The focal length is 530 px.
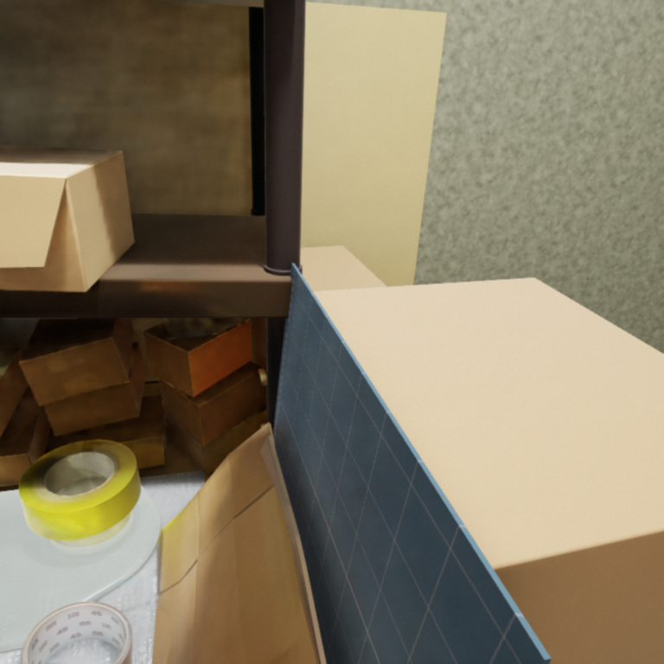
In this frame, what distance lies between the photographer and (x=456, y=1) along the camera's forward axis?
0.79 m

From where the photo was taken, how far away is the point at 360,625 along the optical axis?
379mm

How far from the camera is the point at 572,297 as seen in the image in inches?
42.29

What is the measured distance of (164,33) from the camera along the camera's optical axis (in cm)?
73.0

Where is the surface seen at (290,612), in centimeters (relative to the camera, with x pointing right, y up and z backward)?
(-3.3, -22.2, -42.3)

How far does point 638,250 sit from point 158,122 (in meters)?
0.91

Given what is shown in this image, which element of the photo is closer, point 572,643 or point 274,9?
point 572,643

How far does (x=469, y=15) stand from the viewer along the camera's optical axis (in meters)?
0.80

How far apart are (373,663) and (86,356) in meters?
0.49

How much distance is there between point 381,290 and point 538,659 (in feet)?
1.40

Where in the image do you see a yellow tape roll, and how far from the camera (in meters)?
[124, 489], 0.607 meters

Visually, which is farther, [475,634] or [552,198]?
[552,198]

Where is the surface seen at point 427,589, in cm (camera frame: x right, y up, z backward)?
(5.1, -13.7, -28.5)

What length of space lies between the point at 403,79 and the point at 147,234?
454mm

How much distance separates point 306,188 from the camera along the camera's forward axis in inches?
34.01

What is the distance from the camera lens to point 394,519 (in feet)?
1.07

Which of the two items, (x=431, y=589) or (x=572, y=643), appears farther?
(x=572, y=643)

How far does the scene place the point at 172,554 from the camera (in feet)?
2.02
